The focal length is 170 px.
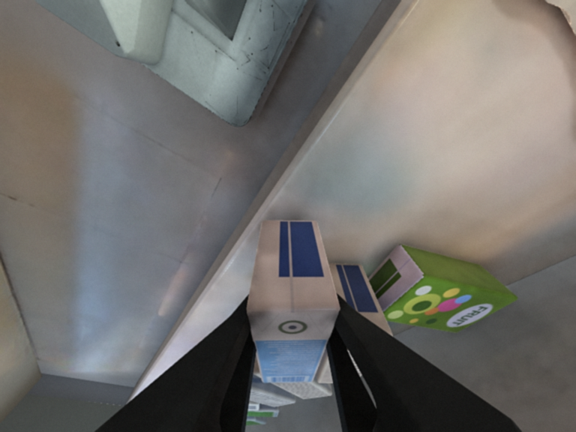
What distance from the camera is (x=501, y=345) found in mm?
170

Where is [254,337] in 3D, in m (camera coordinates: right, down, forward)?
(-0.016, 0.058, 0.082)

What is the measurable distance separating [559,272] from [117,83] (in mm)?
1259

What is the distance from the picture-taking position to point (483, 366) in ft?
0.57

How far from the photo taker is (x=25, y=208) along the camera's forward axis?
3.432ft

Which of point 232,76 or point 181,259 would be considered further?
point 181,259

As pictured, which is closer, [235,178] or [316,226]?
[316,226]

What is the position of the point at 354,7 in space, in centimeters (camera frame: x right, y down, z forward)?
(22.8, -71.9, 59.3)

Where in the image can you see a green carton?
(429, 292)

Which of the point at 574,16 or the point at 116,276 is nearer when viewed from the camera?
the point at 574,16

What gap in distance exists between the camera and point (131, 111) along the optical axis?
2.512ft

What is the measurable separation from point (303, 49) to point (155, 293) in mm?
2007

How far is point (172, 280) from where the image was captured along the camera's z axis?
4.682 ft

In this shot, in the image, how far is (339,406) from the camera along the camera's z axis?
7.2cm

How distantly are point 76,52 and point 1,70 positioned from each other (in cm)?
34.7

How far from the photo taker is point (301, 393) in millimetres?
191

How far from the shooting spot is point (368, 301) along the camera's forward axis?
13.5cm

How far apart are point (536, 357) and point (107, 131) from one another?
4.460ft
